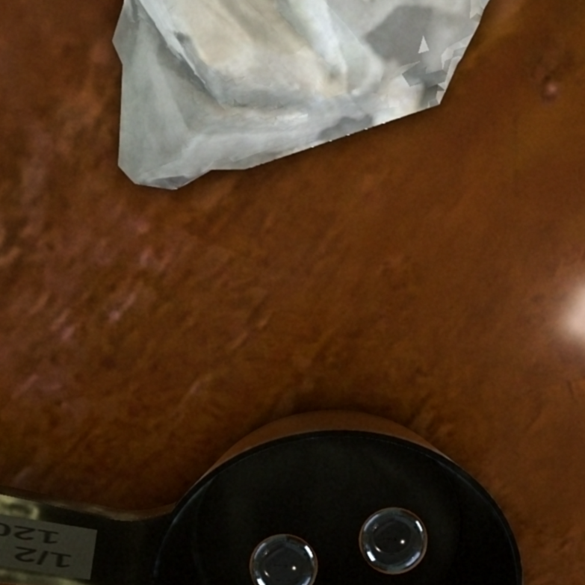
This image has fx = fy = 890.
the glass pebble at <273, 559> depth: 22.7 centimetres
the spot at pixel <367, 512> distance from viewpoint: 23.4 centimetres
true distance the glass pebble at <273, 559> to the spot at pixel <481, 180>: 11.0 centimetres
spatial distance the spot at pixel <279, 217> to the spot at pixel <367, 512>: 8.1 centimetres
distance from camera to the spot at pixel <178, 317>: 22.9 centimetres
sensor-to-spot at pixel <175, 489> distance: 23.6 centimetres
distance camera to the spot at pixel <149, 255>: 22.7 centimetres
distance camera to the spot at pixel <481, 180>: 22.3 centimetres
